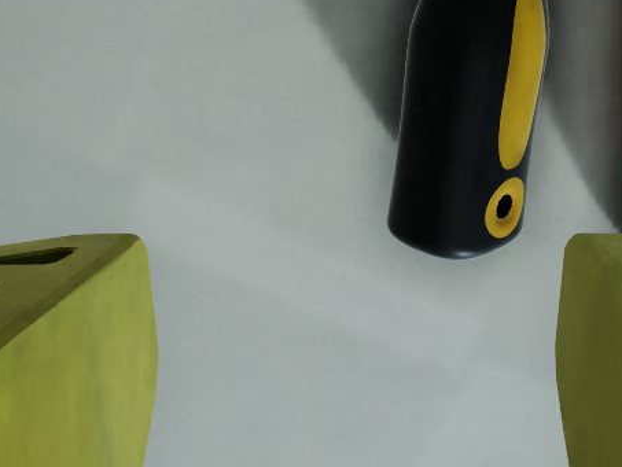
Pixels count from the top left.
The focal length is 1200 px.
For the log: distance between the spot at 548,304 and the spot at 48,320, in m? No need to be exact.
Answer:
I'd say 0.11m.
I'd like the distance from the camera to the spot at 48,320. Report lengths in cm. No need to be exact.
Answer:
Estimated at 7cm.
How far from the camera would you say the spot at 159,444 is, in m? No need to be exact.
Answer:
The depth is 0.18m.
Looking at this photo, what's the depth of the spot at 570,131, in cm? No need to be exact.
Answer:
Somewhere near 16cm.
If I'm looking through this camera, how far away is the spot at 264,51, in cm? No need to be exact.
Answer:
It's 15cm away.
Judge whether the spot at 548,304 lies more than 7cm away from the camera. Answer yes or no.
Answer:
Yes.
